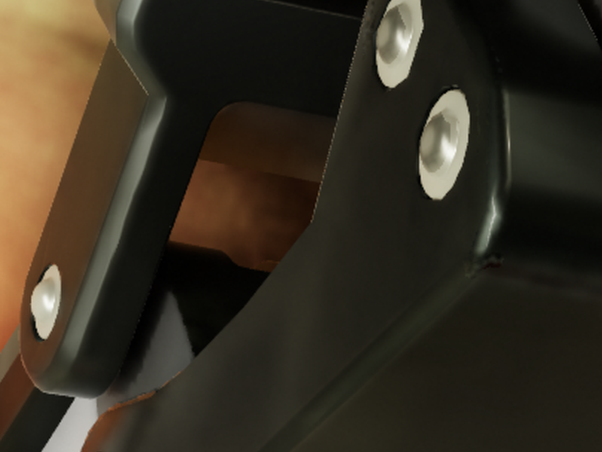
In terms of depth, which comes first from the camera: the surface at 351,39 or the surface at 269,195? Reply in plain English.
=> Out of the surface at 351,39 and the surface at 269,195, closest to the camera is the surface at 351,39.
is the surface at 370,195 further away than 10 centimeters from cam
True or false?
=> true
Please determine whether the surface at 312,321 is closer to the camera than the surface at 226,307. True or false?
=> true
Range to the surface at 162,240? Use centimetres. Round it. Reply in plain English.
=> The camera is separated from the surface at 162,240 by 24 centimeters.
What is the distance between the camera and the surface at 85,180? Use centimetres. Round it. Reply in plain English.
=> The surface at 85,180 has a depth from the camera of 25 centimeters.
